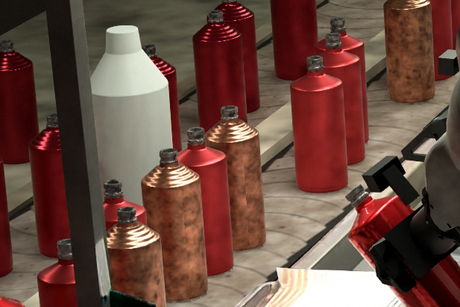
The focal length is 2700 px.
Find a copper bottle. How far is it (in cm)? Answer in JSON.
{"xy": [410, 59], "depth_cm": 449.9}
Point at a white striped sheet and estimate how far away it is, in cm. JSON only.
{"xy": [311, 298], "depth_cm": 357.7}
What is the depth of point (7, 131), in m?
4.484
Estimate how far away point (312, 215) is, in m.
3.982
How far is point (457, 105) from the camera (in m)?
2.776
